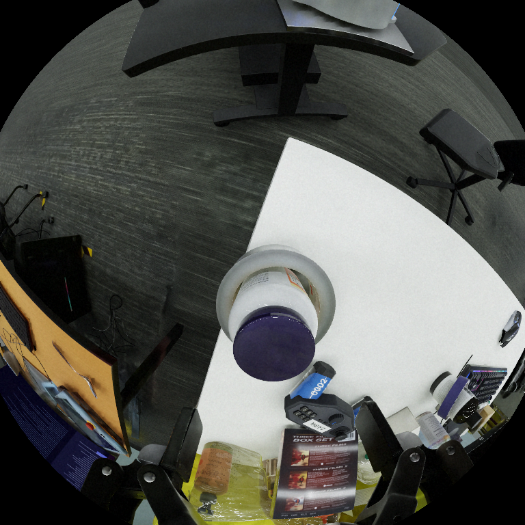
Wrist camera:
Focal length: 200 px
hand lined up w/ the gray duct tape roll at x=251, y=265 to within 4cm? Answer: no
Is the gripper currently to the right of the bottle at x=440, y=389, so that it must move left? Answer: no
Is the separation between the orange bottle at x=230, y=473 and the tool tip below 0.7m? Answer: yes
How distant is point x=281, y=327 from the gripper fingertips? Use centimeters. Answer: 4.6cm
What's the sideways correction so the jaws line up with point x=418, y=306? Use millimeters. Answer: right: 203mm
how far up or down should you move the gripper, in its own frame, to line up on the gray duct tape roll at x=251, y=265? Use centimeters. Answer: up: 6.4cm
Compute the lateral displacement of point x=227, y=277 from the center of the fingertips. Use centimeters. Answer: left: 3.8cm
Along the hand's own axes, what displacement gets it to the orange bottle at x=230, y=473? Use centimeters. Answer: left: 6.3cm, down: 29.4cm, forward: 6.2cm
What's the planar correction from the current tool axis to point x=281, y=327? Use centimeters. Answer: right: 0.1cm, up: 4.2cm
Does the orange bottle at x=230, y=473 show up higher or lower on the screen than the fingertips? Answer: lower
